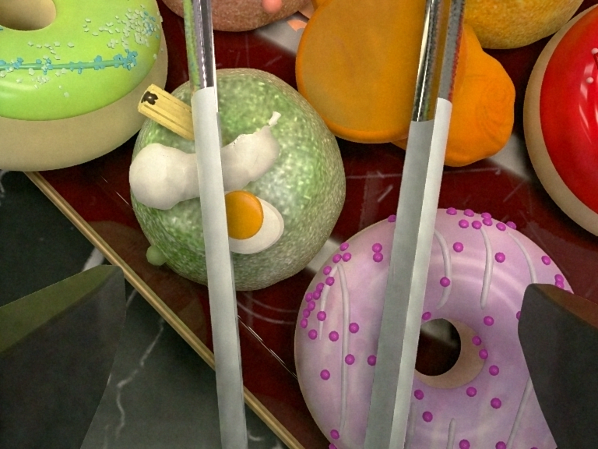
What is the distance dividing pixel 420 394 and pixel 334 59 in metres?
0.081

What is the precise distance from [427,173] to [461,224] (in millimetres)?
26

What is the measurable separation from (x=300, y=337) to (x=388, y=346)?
21mm

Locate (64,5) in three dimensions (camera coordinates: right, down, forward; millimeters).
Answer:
(-54, -50, 144)

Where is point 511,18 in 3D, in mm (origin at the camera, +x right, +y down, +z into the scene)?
(54, -53, 162)

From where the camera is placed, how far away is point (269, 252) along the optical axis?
0.145 meters

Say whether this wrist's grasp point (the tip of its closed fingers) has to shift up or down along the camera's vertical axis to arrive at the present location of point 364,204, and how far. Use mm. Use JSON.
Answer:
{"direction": "up", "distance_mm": 19}

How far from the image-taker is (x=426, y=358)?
0.557 ft

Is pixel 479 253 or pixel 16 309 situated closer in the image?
pixel 16 309

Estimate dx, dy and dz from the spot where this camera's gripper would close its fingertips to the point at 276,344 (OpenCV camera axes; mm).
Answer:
(-10, 18, 56)

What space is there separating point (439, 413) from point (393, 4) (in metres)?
0.095

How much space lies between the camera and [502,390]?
14.0 centimetres

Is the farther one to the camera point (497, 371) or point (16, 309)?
point (497, 371)

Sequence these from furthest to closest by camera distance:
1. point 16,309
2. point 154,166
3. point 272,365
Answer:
point 272,365, point 154,166, point 16,309

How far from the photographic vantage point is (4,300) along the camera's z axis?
0.173 metres

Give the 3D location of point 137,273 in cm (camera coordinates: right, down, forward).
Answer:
(-3.9, 1.2, 15.3)

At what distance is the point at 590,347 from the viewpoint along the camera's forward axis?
0.089 meters

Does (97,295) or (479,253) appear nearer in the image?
(97,295)

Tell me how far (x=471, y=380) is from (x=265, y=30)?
10.8 centimetres

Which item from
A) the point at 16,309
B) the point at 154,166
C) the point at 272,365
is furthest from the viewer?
the point at 272,365

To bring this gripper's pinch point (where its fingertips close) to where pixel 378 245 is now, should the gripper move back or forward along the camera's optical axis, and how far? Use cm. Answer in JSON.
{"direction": "forward", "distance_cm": 3.0}

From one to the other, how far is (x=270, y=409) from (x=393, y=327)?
0.037 m

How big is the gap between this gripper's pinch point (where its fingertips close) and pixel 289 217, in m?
0.033

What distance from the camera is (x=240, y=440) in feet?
0.381

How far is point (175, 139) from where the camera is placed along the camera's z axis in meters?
0.140

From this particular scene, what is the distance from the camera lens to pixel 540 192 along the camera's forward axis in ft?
0.576

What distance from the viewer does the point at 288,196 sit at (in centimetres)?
14.0
